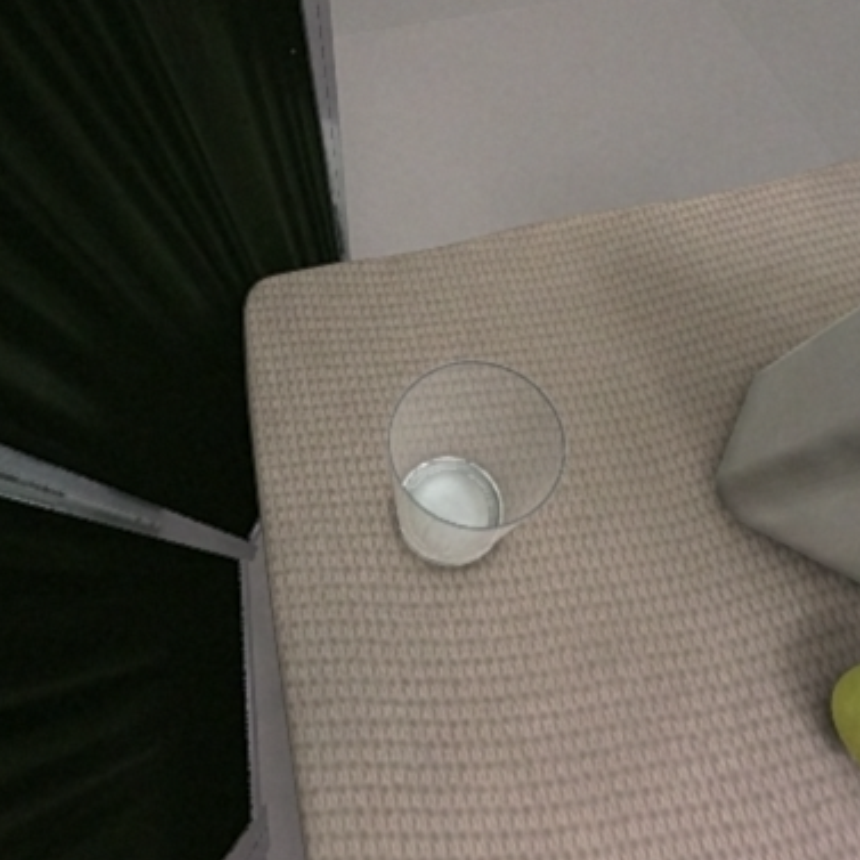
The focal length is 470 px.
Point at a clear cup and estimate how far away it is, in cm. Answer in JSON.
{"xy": [482, 443], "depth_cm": 29.3}
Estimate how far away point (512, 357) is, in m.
0.376
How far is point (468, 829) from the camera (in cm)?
26.9
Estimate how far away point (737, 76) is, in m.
1.457
